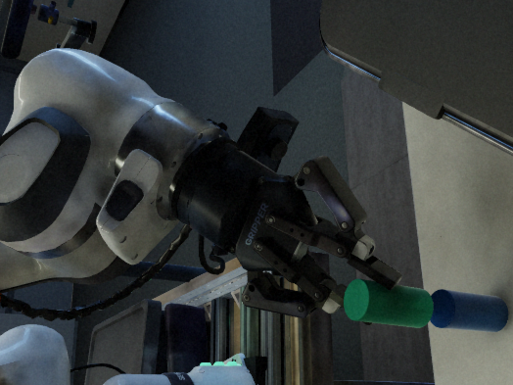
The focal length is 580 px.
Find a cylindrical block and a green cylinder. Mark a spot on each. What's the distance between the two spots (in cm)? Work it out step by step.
Cylindrical block: pixel (469, 312), depth ≈ 44.3 cm
Green cylinder: pixel (394, 305), depth ≈ 41.0 cm
Gap in the image plane ≈ 6.4 cm
Depth gap = 44.3 - 41.0 = 3.3 cm
Distance = √(gap in the image plane² + depth gap²) = √(6.4² + 3.3²) = 7.2 cm
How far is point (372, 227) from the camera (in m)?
2.010
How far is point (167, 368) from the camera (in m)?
1.117
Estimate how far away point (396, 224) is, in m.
1.907
